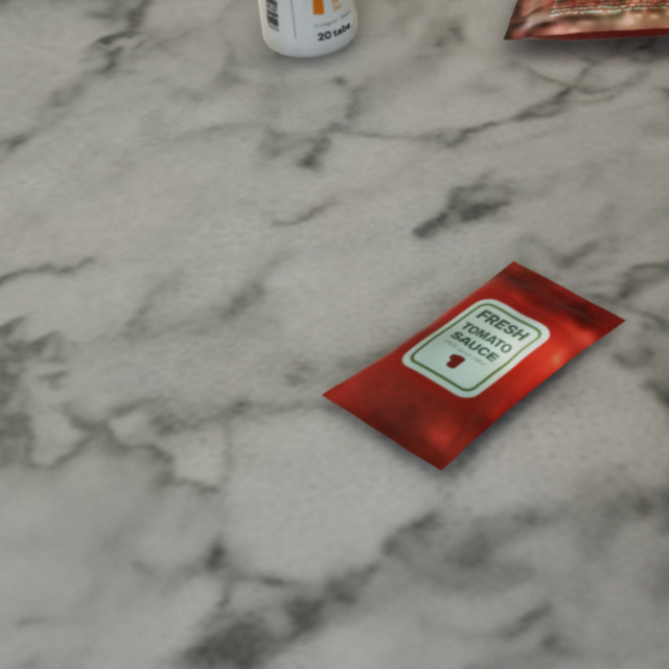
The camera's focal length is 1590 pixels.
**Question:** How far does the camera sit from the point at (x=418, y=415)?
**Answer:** approximately 345 millimeters

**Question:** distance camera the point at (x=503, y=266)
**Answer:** approximately 388 millimeters

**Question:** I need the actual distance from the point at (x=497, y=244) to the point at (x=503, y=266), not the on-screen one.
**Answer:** approximately 9 millimeters

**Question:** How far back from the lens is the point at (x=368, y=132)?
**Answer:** approximately 436 millimeters

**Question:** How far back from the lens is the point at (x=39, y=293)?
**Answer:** approximately 396 millimeters

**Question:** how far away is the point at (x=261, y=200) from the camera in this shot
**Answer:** approximately 417 millimeters

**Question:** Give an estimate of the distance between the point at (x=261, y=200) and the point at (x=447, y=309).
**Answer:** approximately 69 millimeters

